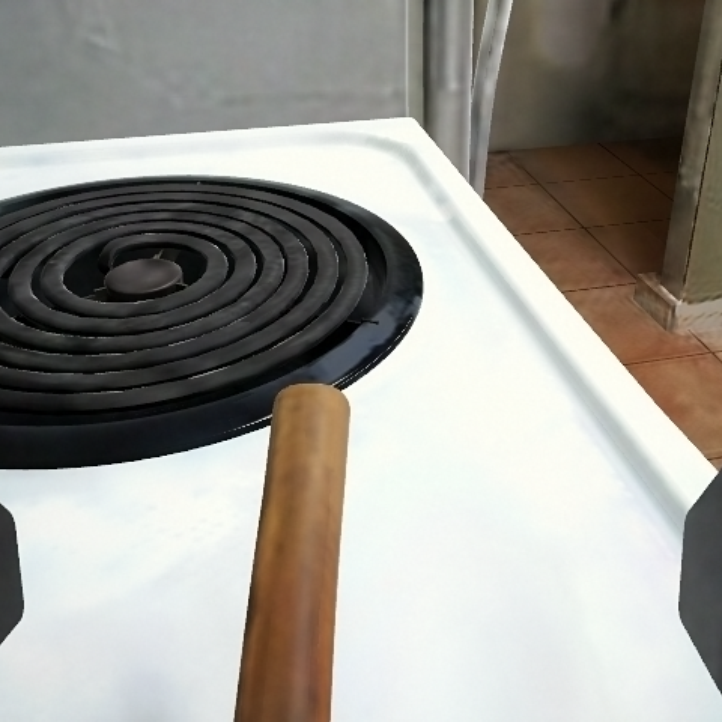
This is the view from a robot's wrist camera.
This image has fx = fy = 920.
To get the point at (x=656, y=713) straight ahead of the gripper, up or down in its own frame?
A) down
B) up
A
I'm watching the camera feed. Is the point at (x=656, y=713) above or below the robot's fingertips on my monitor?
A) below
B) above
A
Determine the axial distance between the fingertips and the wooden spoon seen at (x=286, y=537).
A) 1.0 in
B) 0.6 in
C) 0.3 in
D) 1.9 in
D
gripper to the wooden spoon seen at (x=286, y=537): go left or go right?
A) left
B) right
A
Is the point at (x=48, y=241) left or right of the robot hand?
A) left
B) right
A
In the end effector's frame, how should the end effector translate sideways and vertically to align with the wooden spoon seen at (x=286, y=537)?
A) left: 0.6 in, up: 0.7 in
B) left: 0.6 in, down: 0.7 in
B
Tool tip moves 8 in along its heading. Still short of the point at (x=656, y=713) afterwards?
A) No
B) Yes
A
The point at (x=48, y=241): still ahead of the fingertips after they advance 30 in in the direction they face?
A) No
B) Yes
A
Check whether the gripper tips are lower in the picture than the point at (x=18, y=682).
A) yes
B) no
B
